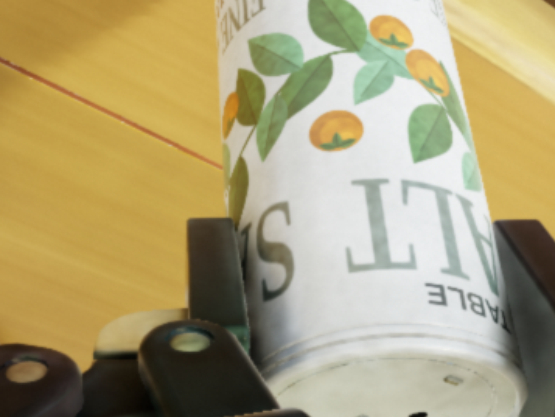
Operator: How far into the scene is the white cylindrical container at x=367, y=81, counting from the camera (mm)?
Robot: I'd estimate 165 millimetres.
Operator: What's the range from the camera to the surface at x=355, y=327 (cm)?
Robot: It's 14.0 centimetres away.
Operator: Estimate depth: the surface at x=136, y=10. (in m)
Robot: About 0.278 metres.
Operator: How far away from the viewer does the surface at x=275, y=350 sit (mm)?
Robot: 144 millimetres, roughly.
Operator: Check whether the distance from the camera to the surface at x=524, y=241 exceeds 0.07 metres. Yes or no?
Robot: yes
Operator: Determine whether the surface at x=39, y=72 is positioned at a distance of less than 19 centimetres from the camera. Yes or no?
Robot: no
